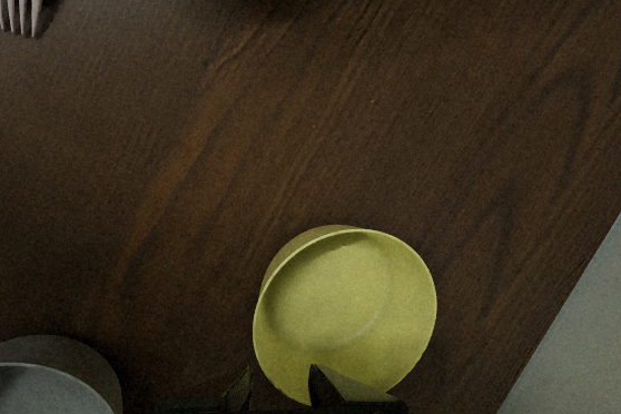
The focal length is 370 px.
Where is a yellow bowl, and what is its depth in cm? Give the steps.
Position in the image: (306, 297)
Opposite edges: (259, 297), (429, 339)
Span in the image = sqrt((429 - 259)^2 + (339 - 297)^2) = 175 px
Actual span ≈ 11.6 cm
Depth = focal length * actual span / span in the image = 370 * 11.6 / 175 = 24.5 cm
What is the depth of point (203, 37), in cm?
22.7
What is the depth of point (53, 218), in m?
0.228
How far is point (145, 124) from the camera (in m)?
0.229
